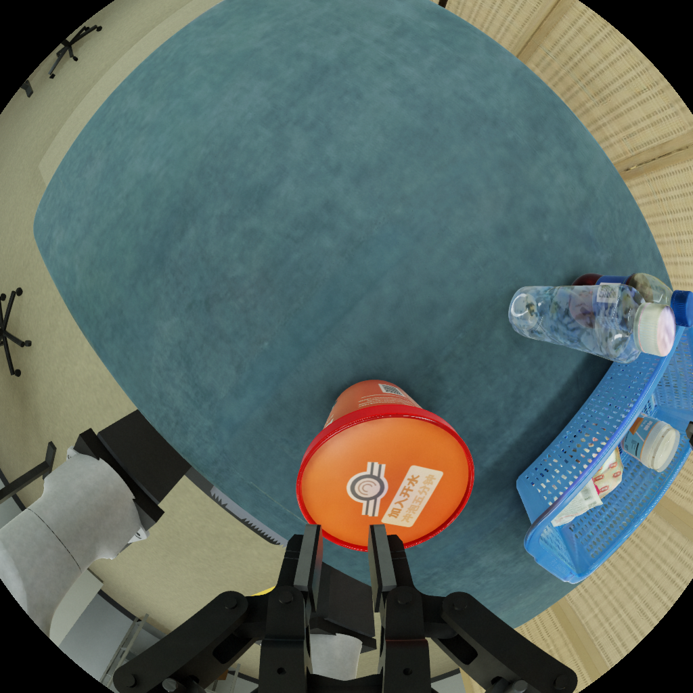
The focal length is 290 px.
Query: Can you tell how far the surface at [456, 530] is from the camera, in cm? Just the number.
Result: 31
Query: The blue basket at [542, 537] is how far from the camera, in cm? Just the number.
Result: 22
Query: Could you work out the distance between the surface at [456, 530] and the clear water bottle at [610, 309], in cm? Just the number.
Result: 33
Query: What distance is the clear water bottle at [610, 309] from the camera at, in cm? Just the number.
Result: 13
